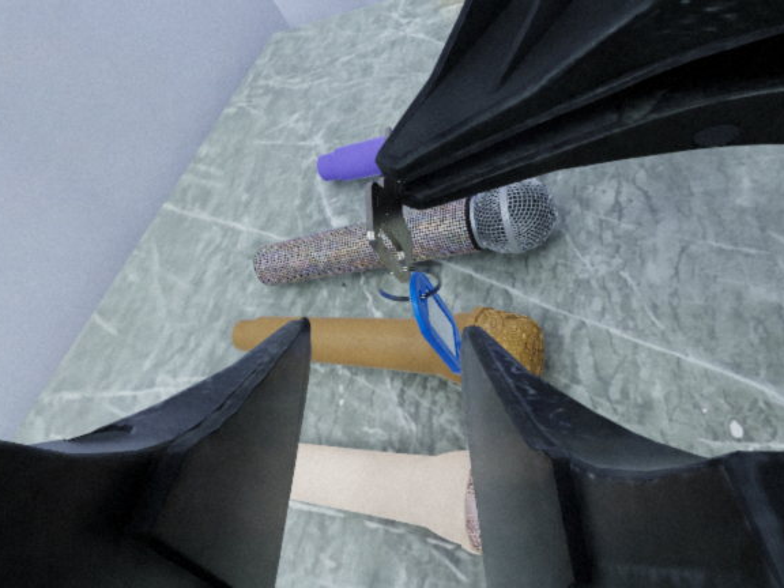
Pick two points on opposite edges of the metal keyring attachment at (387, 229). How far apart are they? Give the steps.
True size ≈ 2.7 cm
Edges: (376, 182), (400, 282)
Size in the image = √((400 − 376)² + (282 − 182)²) = 103 px
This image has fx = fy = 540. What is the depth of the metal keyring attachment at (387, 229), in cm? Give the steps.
Distance from the camera = focal length × true size ÷ size in the image = 540 × 2.7 ÷ 103 = 14.2 cm
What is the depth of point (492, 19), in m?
0.15
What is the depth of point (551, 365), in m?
0.32
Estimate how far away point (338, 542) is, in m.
0.31
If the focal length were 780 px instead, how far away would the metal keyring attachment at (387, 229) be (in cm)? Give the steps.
Distance from the camera = focal length × true size ÷ size in the image = 780 × 2.7 ÷ 103 = 20.4 cm
